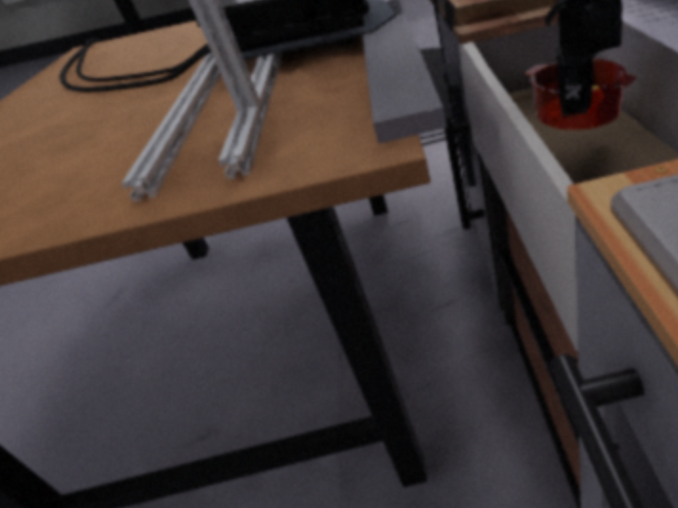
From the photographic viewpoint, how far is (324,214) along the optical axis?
0.43 m

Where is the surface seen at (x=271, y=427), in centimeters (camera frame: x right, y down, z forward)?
(-9.5, 26.6, 88.2)

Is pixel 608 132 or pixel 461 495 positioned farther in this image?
pixel 461 495

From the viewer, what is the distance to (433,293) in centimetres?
97.4

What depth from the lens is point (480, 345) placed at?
2.812 feet

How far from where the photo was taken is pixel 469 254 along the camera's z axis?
1.02 metres

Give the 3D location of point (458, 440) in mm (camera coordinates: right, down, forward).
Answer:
(180, 266, 758)

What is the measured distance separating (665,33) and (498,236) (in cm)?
38.5

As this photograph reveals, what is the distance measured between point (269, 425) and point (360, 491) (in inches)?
7.78

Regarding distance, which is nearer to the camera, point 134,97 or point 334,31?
point 334,31

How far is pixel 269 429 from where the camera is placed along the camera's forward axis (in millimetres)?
881

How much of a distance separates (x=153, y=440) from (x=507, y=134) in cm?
79.0

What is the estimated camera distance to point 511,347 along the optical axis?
2.738 ft

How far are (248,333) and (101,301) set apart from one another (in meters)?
0.42

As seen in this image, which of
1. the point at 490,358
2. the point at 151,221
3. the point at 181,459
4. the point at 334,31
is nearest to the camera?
the point at 151,221

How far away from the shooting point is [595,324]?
0.30 metres

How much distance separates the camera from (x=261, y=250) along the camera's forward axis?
124.2cm
